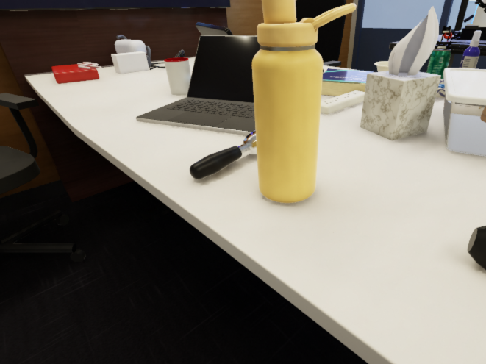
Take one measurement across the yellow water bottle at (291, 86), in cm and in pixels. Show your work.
Actual span ≈ 23.3 cm
Edges: (269, 199), (305, 17)
Span in pixels = √((305 − 269)² + (199 − 17)²) = 186 px
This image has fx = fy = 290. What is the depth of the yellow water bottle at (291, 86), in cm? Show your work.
Depth = focal length × actual span ÷ span in pixels = 290 × 23.3 ÷ 186 = 36.3 cm
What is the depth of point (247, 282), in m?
1.20
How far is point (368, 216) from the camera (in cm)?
38.8
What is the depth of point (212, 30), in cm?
104.5
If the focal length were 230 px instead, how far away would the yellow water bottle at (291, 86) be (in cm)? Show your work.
Depth = focal length × actual span ÷ span in pixels = 230 × 23.3 ÷ 186 = 28.8 cm
